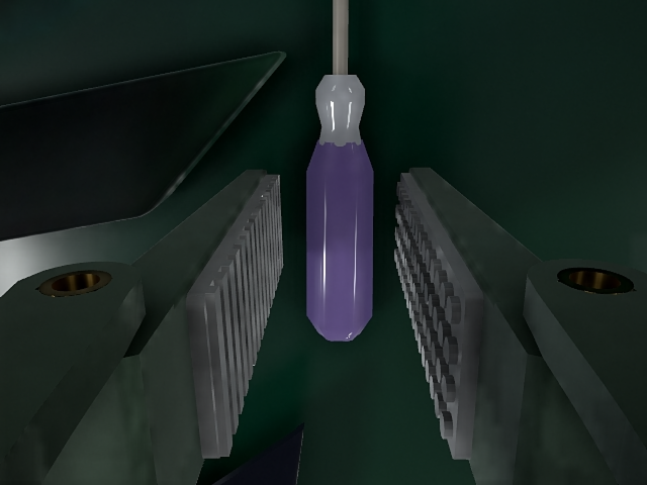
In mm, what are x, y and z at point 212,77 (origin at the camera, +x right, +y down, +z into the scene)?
(-22, -33, 111)

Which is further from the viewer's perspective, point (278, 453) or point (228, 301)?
point (278, 453)

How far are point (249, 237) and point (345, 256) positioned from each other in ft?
0.149

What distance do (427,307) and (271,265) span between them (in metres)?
0.036

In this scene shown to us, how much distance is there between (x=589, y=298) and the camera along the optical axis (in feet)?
0.143

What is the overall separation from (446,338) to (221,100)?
0.237 feet

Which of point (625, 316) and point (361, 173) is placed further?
point (361, 173)

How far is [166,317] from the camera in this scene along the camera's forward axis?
5.3cm

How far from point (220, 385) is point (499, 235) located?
4.1cm

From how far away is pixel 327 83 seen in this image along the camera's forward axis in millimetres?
116

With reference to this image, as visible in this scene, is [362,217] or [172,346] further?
[362,217]

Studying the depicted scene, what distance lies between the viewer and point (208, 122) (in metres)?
0.114

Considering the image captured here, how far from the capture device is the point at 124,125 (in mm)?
114

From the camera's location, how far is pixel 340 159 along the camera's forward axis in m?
0.119

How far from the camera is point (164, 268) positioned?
0.064m

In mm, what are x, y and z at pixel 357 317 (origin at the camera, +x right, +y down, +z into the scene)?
(8, 18, 129)

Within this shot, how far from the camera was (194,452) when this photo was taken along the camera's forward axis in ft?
0.204

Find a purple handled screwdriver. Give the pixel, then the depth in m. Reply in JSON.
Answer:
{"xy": [343, 290], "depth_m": 0.127}
